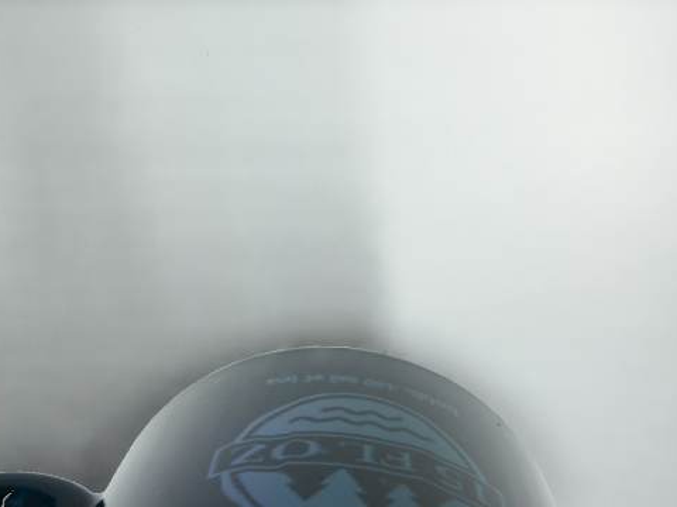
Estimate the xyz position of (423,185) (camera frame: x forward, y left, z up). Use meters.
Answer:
(0.172, -0.016, 0.013)

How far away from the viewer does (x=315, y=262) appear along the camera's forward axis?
17.7cm

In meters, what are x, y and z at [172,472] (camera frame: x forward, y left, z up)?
(0.142, 0.026, -0.035)

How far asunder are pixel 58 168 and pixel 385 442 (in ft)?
0.273

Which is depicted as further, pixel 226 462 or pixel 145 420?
pixel 145 420

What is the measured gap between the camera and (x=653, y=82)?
0.165m

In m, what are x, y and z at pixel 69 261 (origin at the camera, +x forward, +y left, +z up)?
(0.179, 0.054, -0.002)

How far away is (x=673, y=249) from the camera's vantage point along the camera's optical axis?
174mm

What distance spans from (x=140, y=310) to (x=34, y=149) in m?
0.038

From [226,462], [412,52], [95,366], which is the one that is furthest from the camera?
[95,366]

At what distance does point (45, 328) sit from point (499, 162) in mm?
97

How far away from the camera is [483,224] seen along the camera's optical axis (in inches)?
6.85

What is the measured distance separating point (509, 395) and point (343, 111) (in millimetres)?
66

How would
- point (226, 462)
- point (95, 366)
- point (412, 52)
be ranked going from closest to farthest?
point (226, 462)
point (412, 52)
point (95, 366)

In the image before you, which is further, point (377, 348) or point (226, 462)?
point (377, 348)

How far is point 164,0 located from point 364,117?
0.042 meters

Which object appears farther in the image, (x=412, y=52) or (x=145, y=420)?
(x=145, y=420)

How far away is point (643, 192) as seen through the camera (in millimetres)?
171

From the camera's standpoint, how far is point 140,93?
16.9 centimetres

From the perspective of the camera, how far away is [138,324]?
18.2 cm

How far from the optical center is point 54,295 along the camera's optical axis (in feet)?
0.594

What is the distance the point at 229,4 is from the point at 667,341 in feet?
0.348

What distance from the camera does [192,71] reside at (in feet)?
0.548
